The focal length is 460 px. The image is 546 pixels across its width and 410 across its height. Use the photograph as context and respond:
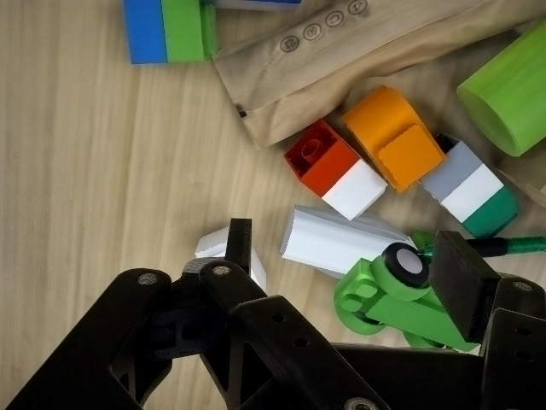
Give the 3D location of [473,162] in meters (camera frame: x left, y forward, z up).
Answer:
(-0.113, 0.258, 0.024)

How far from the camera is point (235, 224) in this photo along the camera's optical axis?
155 mm

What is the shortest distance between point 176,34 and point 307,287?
183 mm

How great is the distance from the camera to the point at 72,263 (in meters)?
0.312

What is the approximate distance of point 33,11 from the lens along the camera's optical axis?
0.858 ft

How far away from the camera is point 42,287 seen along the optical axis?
317mm

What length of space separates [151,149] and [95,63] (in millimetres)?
59

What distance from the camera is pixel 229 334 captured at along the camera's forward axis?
12.1 cm

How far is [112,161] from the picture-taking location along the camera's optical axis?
0.950 feet

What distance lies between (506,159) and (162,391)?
29.2cm

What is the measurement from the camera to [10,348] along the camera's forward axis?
0.333m

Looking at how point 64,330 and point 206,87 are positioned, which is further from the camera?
point 64,330

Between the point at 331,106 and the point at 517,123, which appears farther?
the point at 331,106

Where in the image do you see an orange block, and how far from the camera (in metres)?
(398,121), 0.244 metres

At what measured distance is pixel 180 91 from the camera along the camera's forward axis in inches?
10.87

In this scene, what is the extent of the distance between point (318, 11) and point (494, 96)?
0.105m

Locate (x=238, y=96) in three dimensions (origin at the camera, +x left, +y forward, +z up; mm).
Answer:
(20, 267, 63)
